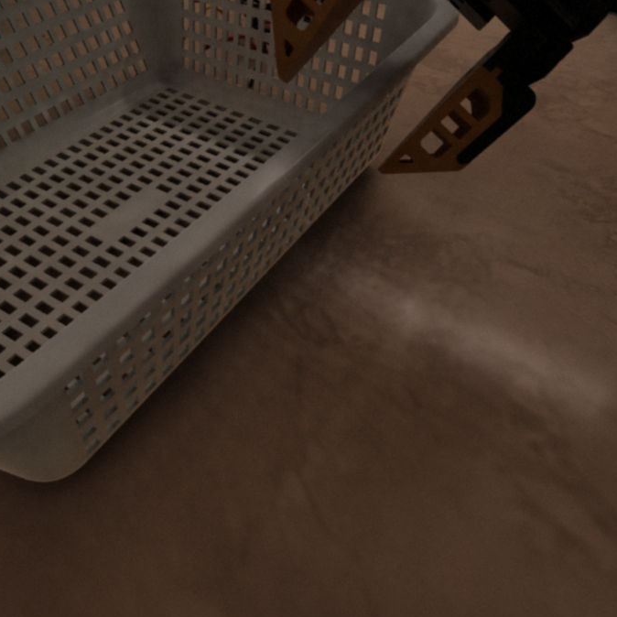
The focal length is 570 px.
depth diff point (209, 125) - point (407, 396) (metres): 0.137
measured depth of point (146, 9) (metres): 0.415
point (249, 508) camera depth (metres): 0.234
larger camera distance point (68, 260) or point (415, 581): point (68, 260)
point (337, 205) distance to camera (metres): 0.357
real distance point (249, 508) to point (415, 581) (metres): 0.070
